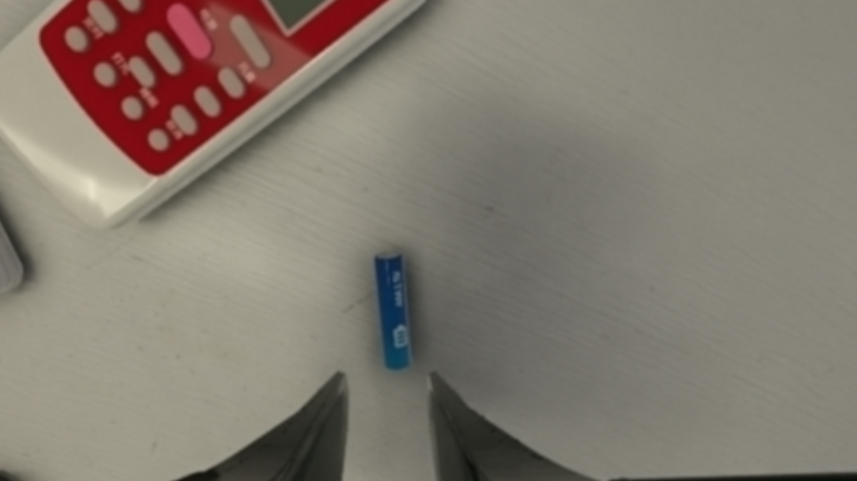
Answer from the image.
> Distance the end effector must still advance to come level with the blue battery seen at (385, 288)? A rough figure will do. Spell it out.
one inch
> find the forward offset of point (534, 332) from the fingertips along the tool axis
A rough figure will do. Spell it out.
one inch
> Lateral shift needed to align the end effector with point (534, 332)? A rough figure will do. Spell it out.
right by two inches
